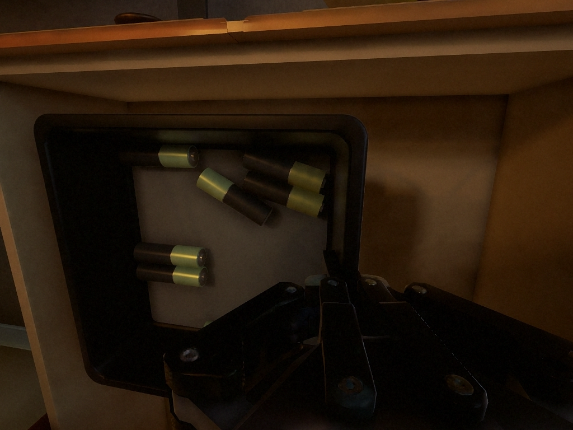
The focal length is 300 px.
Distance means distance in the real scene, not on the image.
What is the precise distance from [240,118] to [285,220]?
77 mm

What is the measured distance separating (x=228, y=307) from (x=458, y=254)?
18.9cm

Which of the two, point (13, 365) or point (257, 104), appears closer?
point (257, 104)

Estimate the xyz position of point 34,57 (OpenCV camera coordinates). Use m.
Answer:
(-0.125, -0.078, 0.146)

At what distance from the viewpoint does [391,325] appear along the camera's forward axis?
0.302 feet

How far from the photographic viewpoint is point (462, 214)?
23.4 cm

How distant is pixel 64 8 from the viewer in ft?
2.85

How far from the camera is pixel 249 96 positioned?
0.23m

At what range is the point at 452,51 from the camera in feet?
0.36

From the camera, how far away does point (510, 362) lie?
0.301 feet

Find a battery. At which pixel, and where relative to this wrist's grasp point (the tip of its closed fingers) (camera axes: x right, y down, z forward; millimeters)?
(300, 179), offset (-20, -50, -5)

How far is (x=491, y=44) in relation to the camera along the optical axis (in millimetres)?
108

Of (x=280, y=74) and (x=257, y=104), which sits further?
(x=257, y=104)

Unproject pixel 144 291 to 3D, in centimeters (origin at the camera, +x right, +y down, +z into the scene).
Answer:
(-11.0, 5.9, 22.7)

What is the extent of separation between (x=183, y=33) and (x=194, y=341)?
0.12 m

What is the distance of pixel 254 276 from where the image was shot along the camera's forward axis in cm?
20.6

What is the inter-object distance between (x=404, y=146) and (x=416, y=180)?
0.094 ft

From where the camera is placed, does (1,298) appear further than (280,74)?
Yes
